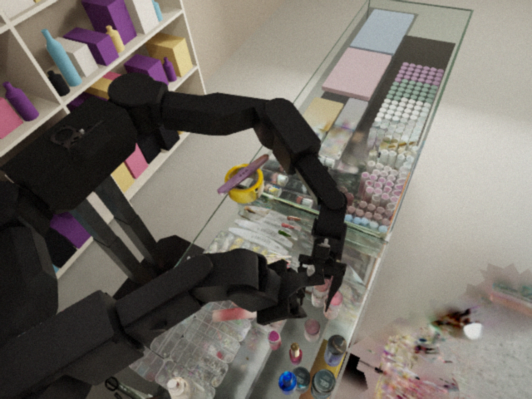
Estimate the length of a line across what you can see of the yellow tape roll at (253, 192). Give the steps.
Physical size ≈ 9.8 cm
Edges: (235, 201), (263, 179)
Size in pixels = √((263 − 235)² + (201 − 179)²) = 36 px
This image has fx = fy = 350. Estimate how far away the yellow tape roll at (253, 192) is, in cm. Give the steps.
Distance from the camera = focal length × physical size / size in pixels = 350 × 9.8 / 36 = 95.3 cm
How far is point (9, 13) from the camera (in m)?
1.410
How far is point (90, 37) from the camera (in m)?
1.817
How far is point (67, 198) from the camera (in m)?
0.761
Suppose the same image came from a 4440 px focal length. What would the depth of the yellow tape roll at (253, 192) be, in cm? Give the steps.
Distance from the camera = focal length × physical size / size in pixels = 4440 × 9.8 / 36 = 1208.7 cm
